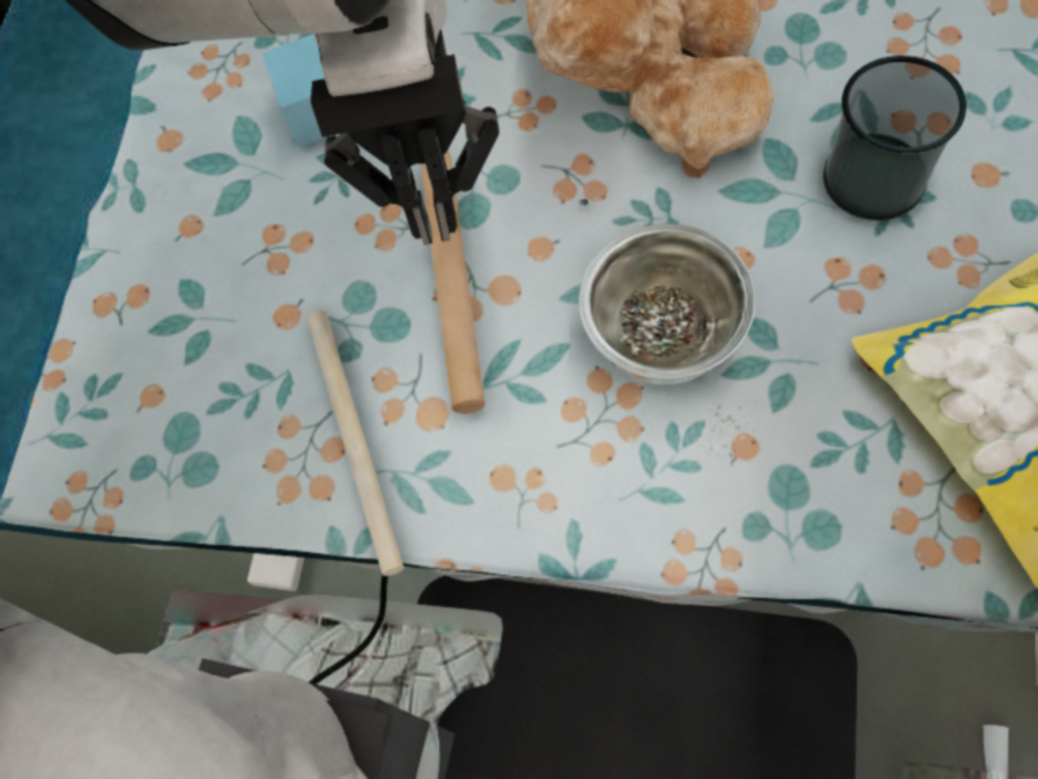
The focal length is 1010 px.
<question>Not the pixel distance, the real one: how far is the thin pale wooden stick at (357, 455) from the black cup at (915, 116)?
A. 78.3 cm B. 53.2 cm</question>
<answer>B</answer>
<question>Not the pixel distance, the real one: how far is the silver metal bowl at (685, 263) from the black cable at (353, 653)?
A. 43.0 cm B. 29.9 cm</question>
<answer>A</answer>
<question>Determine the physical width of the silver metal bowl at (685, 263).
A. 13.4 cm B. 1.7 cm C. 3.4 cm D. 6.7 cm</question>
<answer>A</answer>
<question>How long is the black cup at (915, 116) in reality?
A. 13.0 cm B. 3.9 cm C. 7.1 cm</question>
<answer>A</answer>
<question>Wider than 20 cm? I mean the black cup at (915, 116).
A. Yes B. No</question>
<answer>B</answer>
